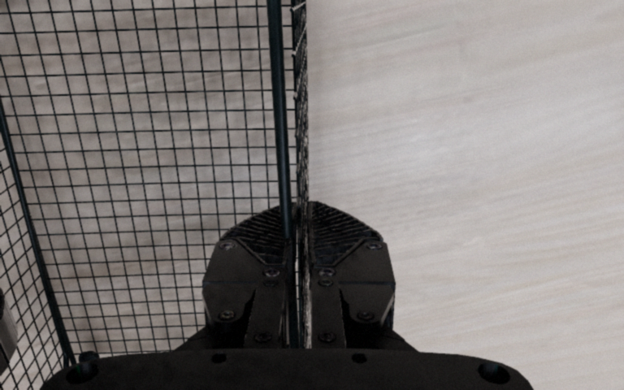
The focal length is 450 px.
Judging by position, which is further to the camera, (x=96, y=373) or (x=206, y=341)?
(x=206, y=341)

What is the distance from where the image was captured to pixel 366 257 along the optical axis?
0.483 feet

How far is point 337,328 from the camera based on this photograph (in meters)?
0.110

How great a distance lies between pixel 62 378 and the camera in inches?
2.94

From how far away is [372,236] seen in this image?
6.55 inches

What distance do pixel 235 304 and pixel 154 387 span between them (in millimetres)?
48

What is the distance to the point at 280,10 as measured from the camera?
0.130 m

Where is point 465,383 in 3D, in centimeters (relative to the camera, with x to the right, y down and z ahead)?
(2.5, 3.1, 7.3)

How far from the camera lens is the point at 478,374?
0.075 m

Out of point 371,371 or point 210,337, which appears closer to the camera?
point 371,371

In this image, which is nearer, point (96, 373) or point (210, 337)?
point (96, 373)

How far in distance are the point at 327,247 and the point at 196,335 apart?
0.054 meters

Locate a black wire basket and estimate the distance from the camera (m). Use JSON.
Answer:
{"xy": [278, 79], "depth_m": 0.137}

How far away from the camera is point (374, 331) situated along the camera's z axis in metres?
0.114

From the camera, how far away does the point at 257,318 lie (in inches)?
4.49

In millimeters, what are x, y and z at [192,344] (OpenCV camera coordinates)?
(-29, 37, 111)

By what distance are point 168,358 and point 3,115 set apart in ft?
0.974
